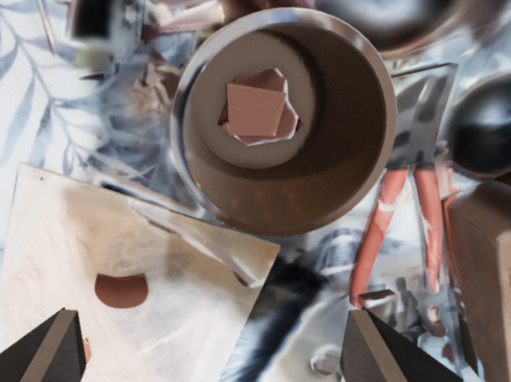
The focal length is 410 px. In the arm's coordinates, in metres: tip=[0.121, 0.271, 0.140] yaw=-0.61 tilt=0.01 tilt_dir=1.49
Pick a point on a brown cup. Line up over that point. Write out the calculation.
Brown cup: pixel (218, 164)
Spot straight below the gripper: (212, 181)
Offset right in the picture ≈ 0.005 m
Offset up in the picture ≈ 0.023 m
Picture right, in the arm's axes = (cos(yaw), sin(yaw)) = (cos(-0.61), sin(-0.61)) = (0.820, -0.573)
Picture up, in the arm's axes = (-sin(yaw), cos(yaw)) = (0.573, 0.820)
Move = offset right × picture right + offset up × picture up = 0.005 × (0.820, -0.573) + 0.023 × (0.573, 0.820) = (0.017, 0.016) m
New position = tip + move = (0.121, 0.271) + (0.017, 0.016) = (0.138, 0.287) m
Length of the move = √(0.017² + 0.016²) = 0.023 m
Already lined up (within 0.02 m)? 0.023 ≥ 0.02, so no
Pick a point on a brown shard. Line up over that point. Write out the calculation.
Brown shard: pixel (288, 118)
Spot straight below the gripper: (212, 181)
Offset right in the picture ≈ 0.056 m
Offset up in the picture ≈ 0.053 m
Picture right, in the arm's axes = (cos(yaw), sin(yaw)) = (cos(-0.61), sin(-0.61)) = (0.820, -0.573)
Picture up, in the arm's axes = (-sin(yaw), cos(yaw)) = (0.573, 0.820)
Move = offset right × picture right + offset up × picture up = 0.056 × (0.820, -0.573) + 0.053 × (0.573, 0.820) = (0.076, 0.011) m
New position = tip + move = (0.121, 0.271) + (0.076, 0.011) = (0.197, 0.282) m
Length of the move = √(0.076² + 0.011²) = 0.077 m
Already lined up (within 0.02 m)? 0.077 ≥ 0.02, so no
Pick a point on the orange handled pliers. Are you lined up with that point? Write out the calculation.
Orange handled pliers: pixel (425, 112)
Spot straight below the gripper: (212, 181)
Offset right in the picture ≈ 0.151 m
Offset up in the picture ≈ 0.058 m
Picture right, in the arm's axes = (cos(yaw), sin(yaw)) = (cos(-0.61), sin(-0.61)) = (0.820, -0.573)
Picture up, in the arm's axes = (-sin(yaw), cos(yaw)) = (0.573, 0.820)
Move = offset right × picture right + offset up × picture up = 0.151 × (0.820, -0.573) + 0.058 × (0.573, 0.820) = (0.157, -0.039) m
New position = tip + move = (0.121, 0.271) + (0.157, -0.039) = (0.278, 0.232) m
Length of the move = √(0.157² + (-0.039)²) = 0.162 m
Lined up (within 0.02 m)? 0.162 ≥ 0.02, so no
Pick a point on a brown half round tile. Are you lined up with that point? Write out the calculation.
Brown half round tile: pixel (126, 291)
Spot straight below the gripper: (212, 181)
Offset right in the picture ≈ -0.076 m
Offset up in the picture ≈ -0.099 m
Picture right, in the arm's axes = (cos(yaw), sin(yaw)) = (cos(-0.61), sin(-0.61)) = (0.820, -0.573)
Picture up, in the arm's axes = (-sin(yaw), cos(yaw)) = (0.573, 0.820)
Move = offset right × picture right + offset up × picture up = -0.076 × (0.820, -0.573) + (-0.099) × (0.573, 0.820) = (-0.119, -0.038) m
New position = tip + move = (0.121, 0.271) + (-0.119, -0.038) = (0.002, 0.233) m
Length of the move = √((-0.119)² + (-0.038)²) = 0.125 m
Lined up (within 0.02 m)? 0.125 ≥ 0.02, so no
